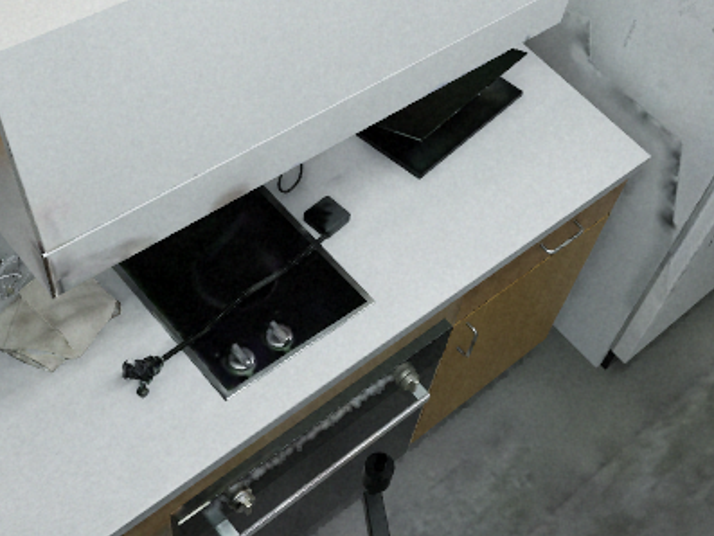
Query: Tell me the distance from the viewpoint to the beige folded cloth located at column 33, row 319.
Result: 1.64 metres
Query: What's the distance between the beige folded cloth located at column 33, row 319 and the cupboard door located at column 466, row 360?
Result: 0.96 metres
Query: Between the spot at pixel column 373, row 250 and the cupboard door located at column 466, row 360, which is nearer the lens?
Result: the spot at pixel column 373, row 250
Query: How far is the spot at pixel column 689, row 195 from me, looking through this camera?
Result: 2.11 metres
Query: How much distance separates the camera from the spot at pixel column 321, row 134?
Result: 1.14 metres
